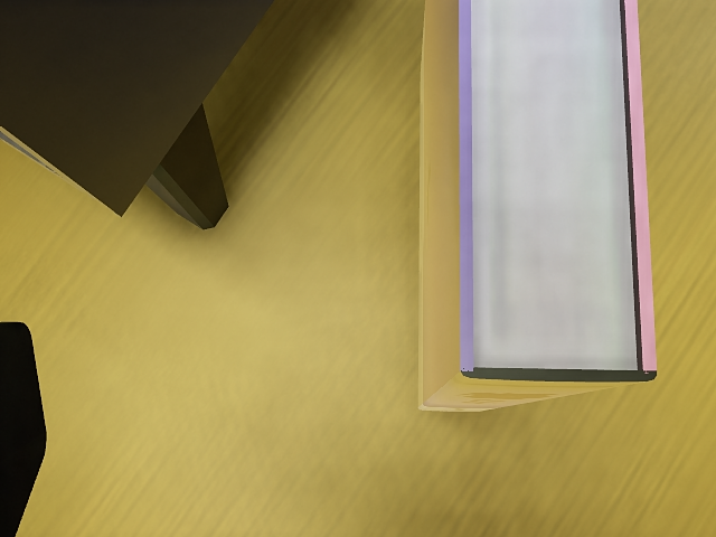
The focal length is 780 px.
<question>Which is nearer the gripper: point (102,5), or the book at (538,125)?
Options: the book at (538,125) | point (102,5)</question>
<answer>the book at (538,125)</answer>
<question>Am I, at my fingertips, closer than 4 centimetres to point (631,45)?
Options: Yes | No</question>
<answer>No</answer>
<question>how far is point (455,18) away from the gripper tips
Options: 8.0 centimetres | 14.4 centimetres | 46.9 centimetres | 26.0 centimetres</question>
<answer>8.0 centimetres</answer>
